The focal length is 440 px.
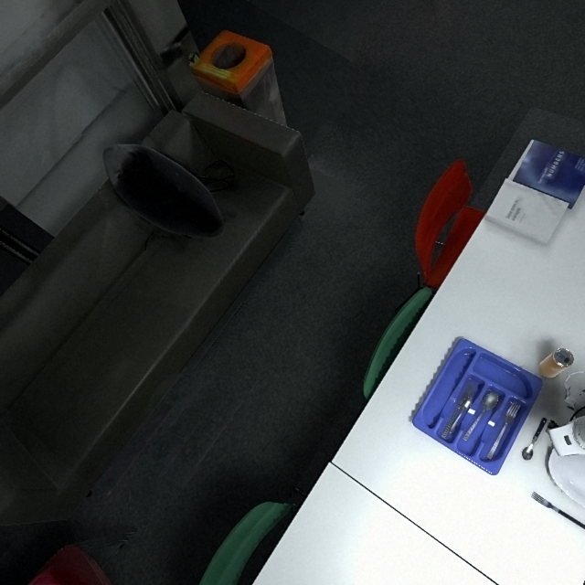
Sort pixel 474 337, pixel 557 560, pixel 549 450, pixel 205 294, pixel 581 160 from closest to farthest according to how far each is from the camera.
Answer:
pixel 557 560 → pixel 549 450 → pixel 474 337 → pixel 581 160 → pixel 205 294

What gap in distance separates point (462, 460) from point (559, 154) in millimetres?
1224

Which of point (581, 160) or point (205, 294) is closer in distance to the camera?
point (581, 160)

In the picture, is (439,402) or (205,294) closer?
(439,402)

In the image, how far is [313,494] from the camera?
4.758 ft

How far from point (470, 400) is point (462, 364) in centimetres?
12.6

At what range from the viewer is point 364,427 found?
150.0 cm

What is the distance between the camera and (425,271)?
5.967ft

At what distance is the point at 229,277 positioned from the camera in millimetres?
2283

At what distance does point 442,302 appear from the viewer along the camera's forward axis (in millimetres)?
1618

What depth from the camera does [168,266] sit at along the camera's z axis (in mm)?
2329

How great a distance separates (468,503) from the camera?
1.353 metres

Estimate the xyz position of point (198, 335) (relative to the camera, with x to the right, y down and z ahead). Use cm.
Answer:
(-48.8, 22.6, 231.1)

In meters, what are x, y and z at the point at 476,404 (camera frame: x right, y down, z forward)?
(0.598, 0.363, 1.439)

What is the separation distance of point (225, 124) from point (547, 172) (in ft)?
4.943

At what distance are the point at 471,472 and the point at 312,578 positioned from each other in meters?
0.589

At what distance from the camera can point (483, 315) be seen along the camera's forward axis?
5.150ft
